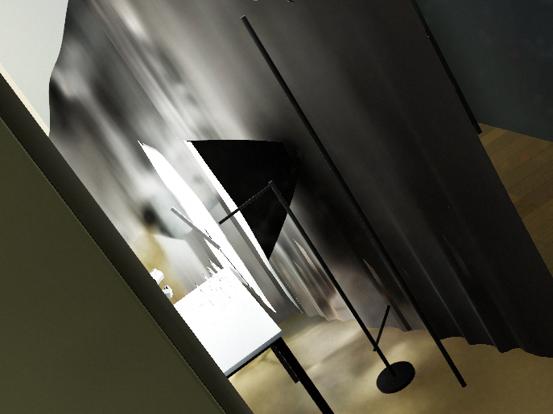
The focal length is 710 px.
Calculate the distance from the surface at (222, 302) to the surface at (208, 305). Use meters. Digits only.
0.11
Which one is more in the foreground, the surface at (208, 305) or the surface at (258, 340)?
surface at (258, 340)
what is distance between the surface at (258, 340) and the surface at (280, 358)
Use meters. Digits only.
1.01
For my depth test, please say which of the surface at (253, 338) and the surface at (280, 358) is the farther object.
surface at (280, 358)
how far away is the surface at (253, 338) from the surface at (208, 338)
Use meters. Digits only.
0.30
